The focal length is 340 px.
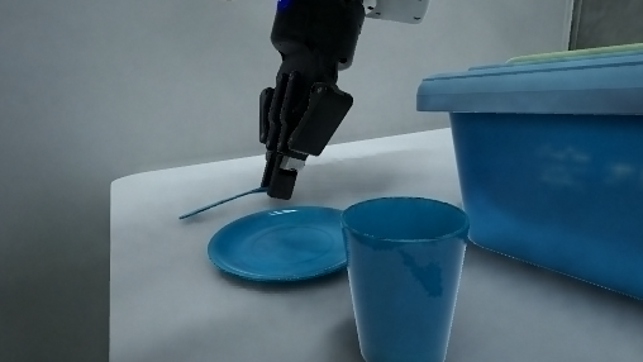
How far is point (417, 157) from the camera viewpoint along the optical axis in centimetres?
47.7

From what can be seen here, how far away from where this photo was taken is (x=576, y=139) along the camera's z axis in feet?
0.464

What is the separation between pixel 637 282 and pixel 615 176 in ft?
0.156

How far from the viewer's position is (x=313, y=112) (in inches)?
10.03

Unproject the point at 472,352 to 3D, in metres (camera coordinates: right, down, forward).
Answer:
(0.055, 0.063, 0.121)

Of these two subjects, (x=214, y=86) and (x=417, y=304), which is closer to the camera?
(x=417, y=304)

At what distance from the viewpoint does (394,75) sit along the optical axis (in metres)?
0.691

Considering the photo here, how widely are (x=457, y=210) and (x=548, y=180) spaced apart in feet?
0.239

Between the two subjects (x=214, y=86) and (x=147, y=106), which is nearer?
(x=147, y=106)

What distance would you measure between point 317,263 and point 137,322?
0.090m

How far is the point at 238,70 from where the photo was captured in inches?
21.20

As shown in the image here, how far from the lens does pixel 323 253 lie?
199 millimetres

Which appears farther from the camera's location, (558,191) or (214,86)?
(214,86)

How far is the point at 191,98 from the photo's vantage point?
51.2 centimetres

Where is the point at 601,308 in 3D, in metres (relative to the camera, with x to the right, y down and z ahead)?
(0.119, 0.054, 0.139)

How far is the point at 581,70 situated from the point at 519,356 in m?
0.109

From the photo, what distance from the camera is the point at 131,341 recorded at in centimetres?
14.1
